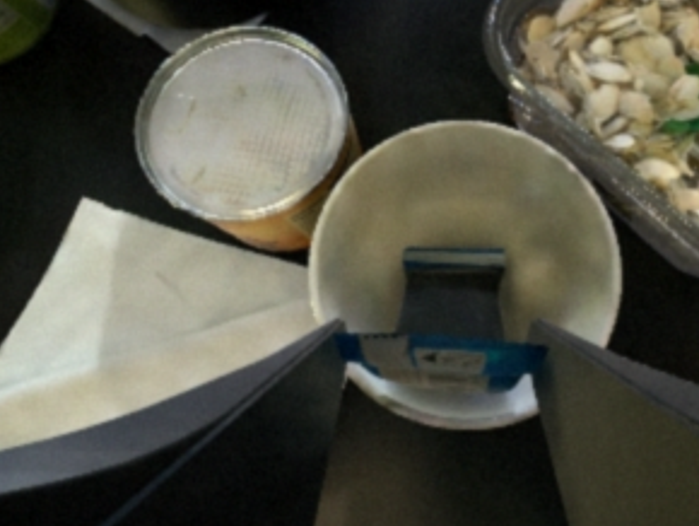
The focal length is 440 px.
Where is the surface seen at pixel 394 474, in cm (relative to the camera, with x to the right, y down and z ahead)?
(2.5, 9.7, 20.8)

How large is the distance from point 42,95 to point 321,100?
18.7cm

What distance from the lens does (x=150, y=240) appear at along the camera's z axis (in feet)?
0.816

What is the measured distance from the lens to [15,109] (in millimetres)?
279

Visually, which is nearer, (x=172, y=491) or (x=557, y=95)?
(x=172, y=491)

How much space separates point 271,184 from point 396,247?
0.210 ft

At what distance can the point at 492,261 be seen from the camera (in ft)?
0.651

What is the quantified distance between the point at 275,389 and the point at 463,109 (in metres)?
0.209

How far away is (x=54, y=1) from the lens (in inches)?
11.20

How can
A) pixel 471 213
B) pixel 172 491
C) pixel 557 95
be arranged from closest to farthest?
pixel 172 491
pixel 557 95
pixel 471 213

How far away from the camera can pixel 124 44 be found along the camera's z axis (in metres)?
0.276

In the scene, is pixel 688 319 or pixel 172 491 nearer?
pixel 172 491

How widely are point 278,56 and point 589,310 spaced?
0.542 ft

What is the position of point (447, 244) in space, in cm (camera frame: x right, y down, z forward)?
(5.2, -1.0, 21.2)

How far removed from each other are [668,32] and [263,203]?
0.641 feet

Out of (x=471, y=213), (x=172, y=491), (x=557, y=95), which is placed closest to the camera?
(x=172, y=491)

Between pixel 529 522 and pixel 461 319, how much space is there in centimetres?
10.9

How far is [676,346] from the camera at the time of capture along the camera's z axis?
192 mm

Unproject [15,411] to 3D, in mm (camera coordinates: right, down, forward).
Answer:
(-145, 65, 233)

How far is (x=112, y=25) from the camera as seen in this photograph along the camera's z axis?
0.280m

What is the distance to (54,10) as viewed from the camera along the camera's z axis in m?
0.285

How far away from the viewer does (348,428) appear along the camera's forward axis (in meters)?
0.216
